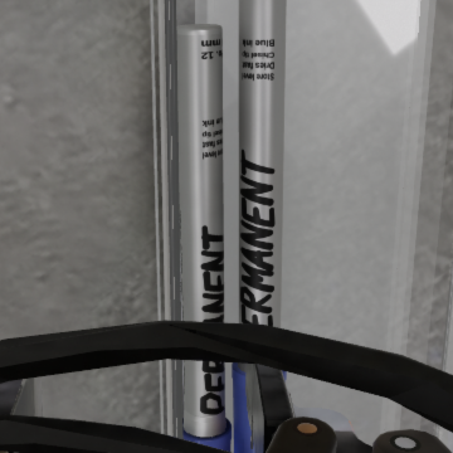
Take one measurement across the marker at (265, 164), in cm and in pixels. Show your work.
Actual size ≈ 1.2 cm
Opposite edges: (239, 164), (283, 164)
Size in pixels = 283 - 239 = 44 px
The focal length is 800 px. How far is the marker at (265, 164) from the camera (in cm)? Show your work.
Distance = focal length · actual size / size in pixels = 800 · 1.2 / 44 = 21.8 cm
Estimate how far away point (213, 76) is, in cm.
21.8
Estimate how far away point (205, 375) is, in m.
0.245
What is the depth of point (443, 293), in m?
0.267
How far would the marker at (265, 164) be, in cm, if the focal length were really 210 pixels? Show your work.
Distance = focal length · actual size / size in pixels = 210 · 1.2 / 44 = 5.7 cm
